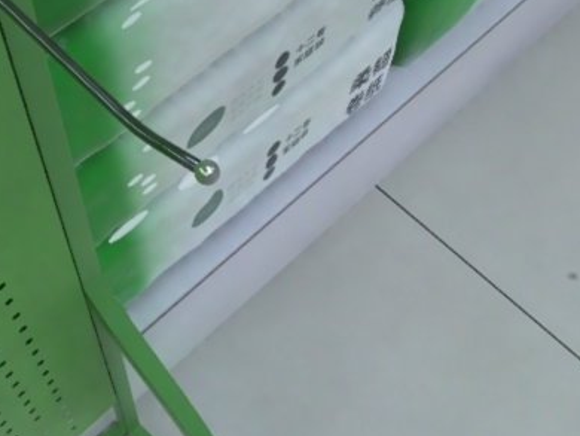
**Question:** Of the point at (556, 107) and the point at (88, 158), which has the smaller depth?
**Answer:** the point at (88, 158)

**Question:** Of the point at (75, 43) and the point at (341, 225), which has the smaller depth?
**Answer:** the point at (75, 43)

**Question:** Of the point at (61, 412) and the point at (211, 244), which has the smaller depth?
**Answer:** the point at (61, 412)

**Question:** Distance from the point at (341, 225) to the point at (211, 244)?
**Answer:** 295 millimetres

**Question:** Can you tell if the point at (293, 75) is more than 600 millimetres away from the camera? Write 1 for yes and 0 for no.
**Answer:** 1

**Question:** how far is the point at (88, 158) from the point at (75, 43) in real life
**Answer:** 131 millimetres

